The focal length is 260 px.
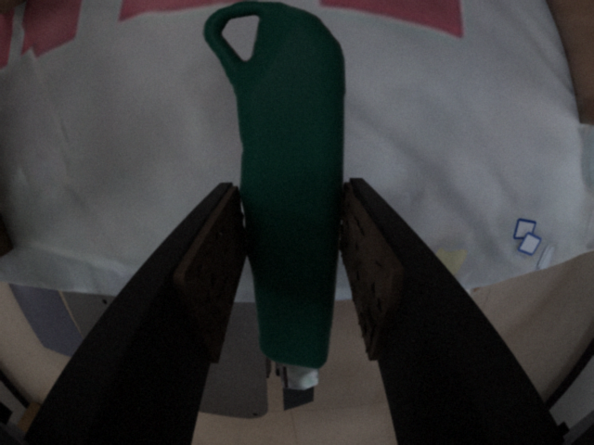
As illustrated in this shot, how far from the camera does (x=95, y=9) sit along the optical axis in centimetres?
9.2

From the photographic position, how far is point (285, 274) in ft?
0.250

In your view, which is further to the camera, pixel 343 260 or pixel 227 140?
pixel 227 140

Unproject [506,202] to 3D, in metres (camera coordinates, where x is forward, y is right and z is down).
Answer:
(0.142, 0.148, -0.014)

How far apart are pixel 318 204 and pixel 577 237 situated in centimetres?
29.7

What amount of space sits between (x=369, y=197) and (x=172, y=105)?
0.120 meters

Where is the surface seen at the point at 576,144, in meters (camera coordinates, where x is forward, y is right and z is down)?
(0.122, 0.243, -0.068)

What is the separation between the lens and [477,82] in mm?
115

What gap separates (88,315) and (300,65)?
25.80 inches

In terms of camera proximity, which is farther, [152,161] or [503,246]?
[503,246]

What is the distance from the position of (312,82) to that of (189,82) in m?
0.095

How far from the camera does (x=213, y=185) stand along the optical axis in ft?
0.453

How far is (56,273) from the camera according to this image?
0.161 m

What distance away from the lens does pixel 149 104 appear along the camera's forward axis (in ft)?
0.395

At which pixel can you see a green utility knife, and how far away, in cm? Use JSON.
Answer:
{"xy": [287, 142], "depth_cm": 6.3}

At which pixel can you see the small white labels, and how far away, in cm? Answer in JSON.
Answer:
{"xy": [532, 243], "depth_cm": 15.1}

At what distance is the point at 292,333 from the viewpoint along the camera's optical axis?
0.278ft

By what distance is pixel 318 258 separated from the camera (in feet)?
0.244

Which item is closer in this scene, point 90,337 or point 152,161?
point 90,337
